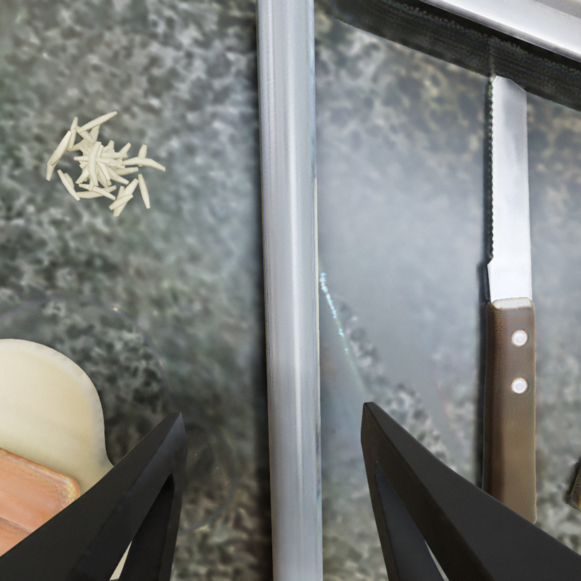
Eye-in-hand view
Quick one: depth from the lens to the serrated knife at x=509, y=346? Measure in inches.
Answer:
Estimated at 7.0 inches.
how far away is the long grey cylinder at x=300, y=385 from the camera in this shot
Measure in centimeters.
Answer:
Its depth is about 16.3 centimeters.
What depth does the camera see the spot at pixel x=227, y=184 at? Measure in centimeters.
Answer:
Roughly 17.6 centimeters from the viewpoint.
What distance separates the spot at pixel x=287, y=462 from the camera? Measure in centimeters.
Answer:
It's roughly 16.7 centimeters from the lens.
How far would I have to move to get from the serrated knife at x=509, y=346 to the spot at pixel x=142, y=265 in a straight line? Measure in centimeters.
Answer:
~17.1 centimeters
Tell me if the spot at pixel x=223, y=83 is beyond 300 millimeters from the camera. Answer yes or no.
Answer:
no
